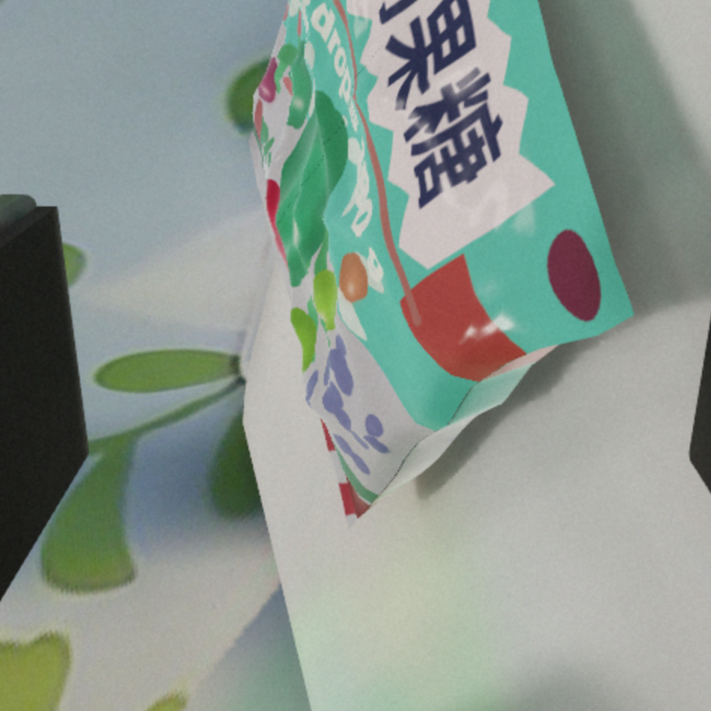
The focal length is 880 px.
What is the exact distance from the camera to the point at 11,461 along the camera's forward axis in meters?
0.078

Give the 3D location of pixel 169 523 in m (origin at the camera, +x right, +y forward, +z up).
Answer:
(-0.089, 0.425, -0.080)

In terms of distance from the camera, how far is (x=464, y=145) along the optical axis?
13.7 centimetres

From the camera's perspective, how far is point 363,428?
180 mm

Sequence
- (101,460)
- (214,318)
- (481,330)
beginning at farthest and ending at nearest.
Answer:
(101,460), (214,318), (481,330)

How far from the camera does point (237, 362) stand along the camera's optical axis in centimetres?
40.1

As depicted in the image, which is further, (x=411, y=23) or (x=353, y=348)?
(x=353, y=348)

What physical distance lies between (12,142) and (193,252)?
8.3cm

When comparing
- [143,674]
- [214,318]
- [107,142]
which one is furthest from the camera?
[143,674]

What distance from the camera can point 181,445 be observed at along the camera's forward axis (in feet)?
1.437

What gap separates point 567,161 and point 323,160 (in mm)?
78

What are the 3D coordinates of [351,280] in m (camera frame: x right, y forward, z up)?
(-0.001, 0.166, 0.014)

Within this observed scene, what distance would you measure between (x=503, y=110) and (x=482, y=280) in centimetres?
2.6

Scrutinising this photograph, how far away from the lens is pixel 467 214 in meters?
0.133

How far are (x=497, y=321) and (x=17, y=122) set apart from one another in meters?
0.173

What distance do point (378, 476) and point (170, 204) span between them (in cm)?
14.2

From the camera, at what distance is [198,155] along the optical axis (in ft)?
0.902

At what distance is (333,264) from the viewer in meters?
0.173

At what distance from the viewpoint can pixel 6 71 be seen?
0.229m

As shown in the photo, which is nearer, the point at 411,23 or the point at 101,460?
the point at 411,23

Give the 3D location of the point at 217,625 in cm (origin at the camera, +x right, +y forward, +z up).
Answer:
(-6.3, 40.6, -12.3)

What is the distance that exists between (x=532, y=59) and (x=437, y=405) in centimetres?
5.9

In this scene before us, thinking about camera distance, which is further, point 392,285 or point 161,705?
point 161,705
